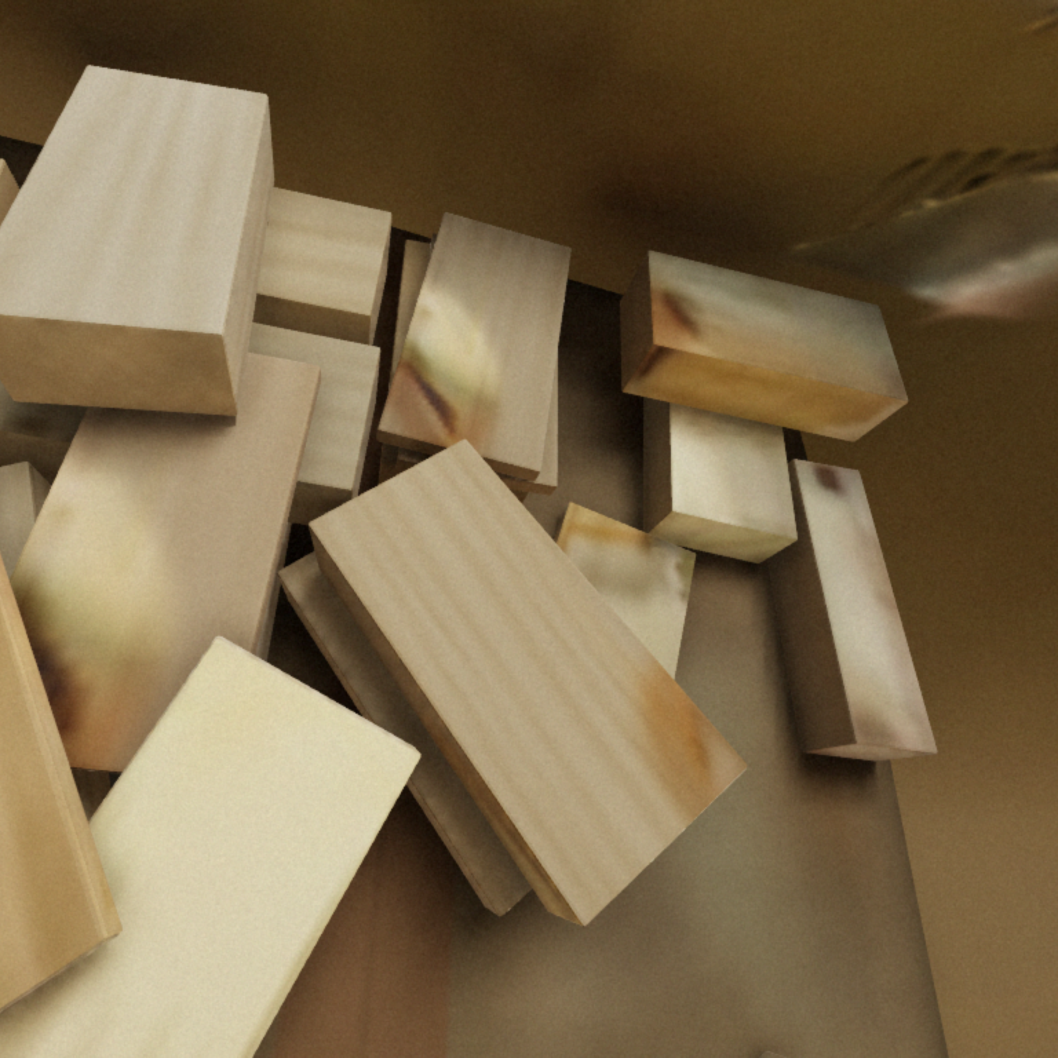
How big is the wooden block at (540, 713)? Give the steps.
Physical size ≈ 9.8 cm
Edge pixels: (354, 497), (660, 852)
Size in pixels = √((660 − 354)² + (852 − 497)²) = 469 px
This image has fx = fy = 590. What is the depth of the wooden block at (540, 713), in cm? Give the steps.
Depth = focal length × physical size / size in pixels = 590 × 9.8 / 469 = 12.3 cm
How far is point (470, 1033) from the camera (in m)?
0.140
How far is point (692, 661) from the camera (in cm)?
19.2
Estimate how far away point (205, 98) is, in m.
0.159
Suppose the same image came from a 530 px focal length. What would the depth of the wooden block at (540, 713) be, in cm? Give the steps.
Depth = focal length × physical size / size in pixels = 530 × 9.8 / 469 = 11.1 cm
